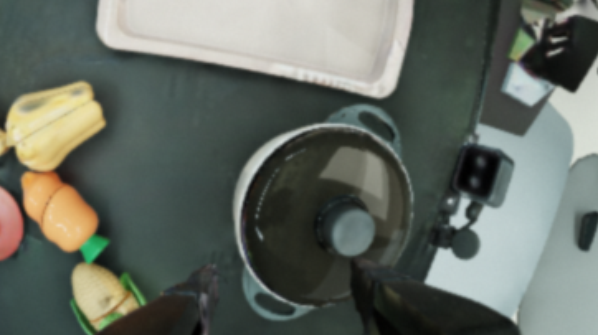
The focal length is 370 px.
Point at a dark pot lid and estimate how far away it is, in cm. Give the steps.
Position in the image: (298, 240)
Endpoints: (252, 272), (397, 156)
Size in the image = sqrt((397 - 252)**2 + (272 - 156)**2) = 186 px
Actual size ~ 11.0 cm
Depth = focal length * actual size / size in the image = 370 * 11.0 / 186 = 21.9 cm
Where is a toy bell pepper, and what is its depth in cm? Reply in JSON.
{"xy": [43, 154], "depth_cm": 18.3}
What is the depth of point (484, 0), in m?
0.259
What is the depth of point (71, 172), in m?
0.232
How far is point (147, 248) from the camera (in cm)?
25.9
